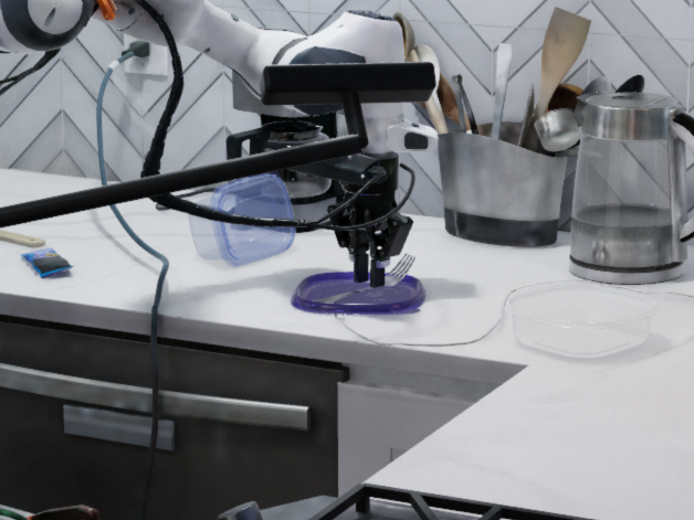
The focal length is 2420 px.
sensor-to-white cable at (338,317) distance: 3.07 m
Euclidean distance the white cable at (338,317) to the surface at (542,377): 0.34 m
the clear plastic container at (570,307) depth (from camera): 3.05 m
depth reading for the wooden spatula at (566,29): 3.37 m
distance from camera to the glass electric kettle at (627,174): 3.20 m
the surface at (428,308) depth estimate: 3.12 m
